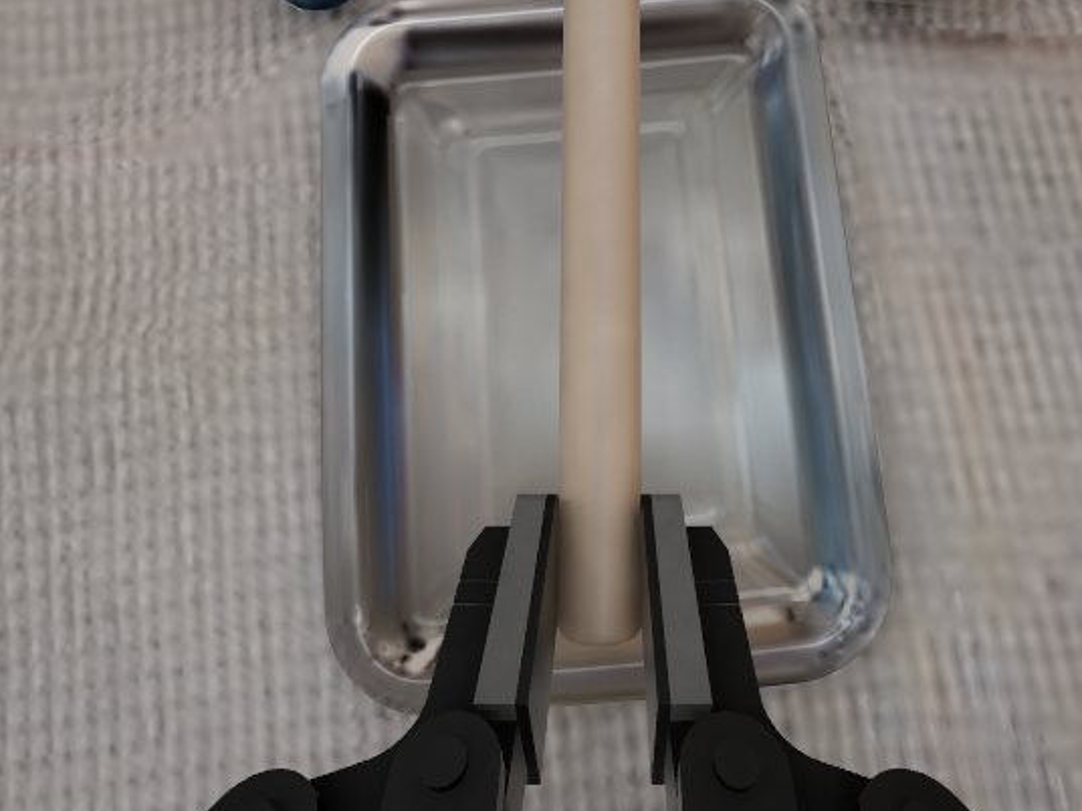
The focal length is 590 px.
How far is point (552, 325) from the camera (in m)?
0.226
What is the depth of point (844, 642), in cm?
19.4
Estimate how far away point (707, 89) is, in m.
0.239
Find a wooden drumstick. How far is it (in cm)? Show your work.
Pixel: (594, 309)
Endpoints: (561, 216), (639, 216)
Span in the image = 639 − 561 = 78 px
Real span ≈ 1.5 cm
Distance from the camera = focal length × real span ÷ span in the image = 590 × 1.5 ÷ 78 = 11.3 cm
